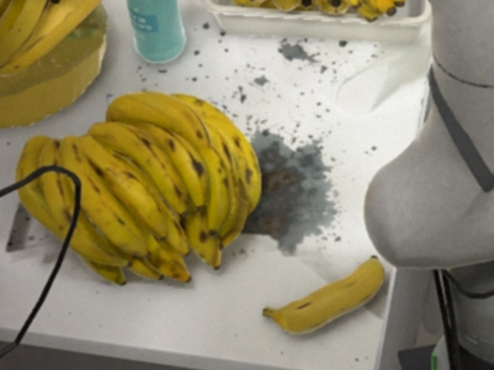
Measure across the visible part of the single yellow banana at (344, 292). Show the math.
Physical size ≈ 13.1 cm
Edges: (278, 324), (384, 273)
Apparent size = √((384 − 278)² + (324 − 273)²) = 118 px
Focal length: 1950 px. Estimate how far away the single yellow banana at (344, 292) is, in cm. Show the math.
Distance from the camera = focal length × physical size / apparent size = 1950 × 13.1 / 118 = 216.5 cm
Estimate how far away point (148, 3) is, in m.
2.326
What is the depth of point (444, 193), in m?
1.717
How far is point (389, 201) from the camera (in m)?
1.745
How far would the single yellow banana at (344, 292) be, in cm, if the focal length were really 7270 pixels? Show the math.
Distance from the camera = focal length × physical size / apparent size = 7270 × 13.1 / 118 = 807.1 cm
